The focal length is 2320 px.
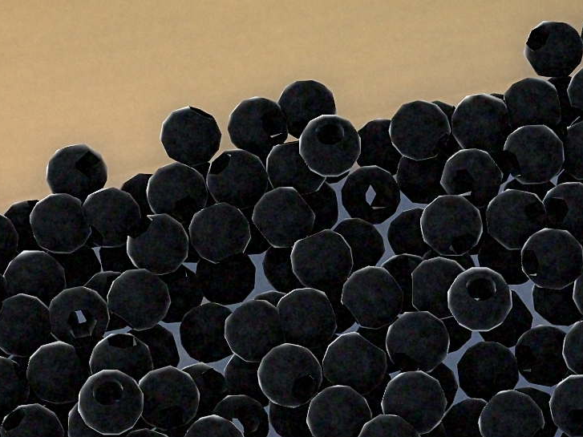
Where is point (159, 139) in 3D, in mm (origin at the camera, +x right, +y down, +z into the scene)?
(-31, -19, 549)

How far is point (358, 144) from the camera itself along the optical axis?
1.749ft

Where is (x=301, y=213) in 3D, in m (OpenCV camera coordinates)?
(0.002, -0.001, 0.534)

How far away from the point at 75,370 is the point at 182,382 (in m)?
0.025

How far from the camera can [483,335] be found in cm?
53.6

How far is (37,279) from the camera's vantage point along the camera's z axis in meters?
0.529

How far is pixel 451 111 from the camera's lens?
1.835 feet

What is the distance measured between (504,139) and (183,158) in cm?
7.6

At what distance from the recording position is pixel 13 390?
516 mm

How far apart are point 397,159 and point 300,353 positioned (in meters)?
0.067

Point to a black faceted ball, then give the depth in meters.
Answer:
(491,311), 0.510 meters

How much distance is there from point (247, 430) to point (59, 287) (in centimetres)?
5.4

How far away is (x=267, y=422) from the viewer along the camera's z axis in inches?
20.77

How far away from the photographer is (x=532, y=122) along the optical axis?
1.791ft

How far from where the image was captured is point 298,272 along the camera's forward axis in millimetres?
532
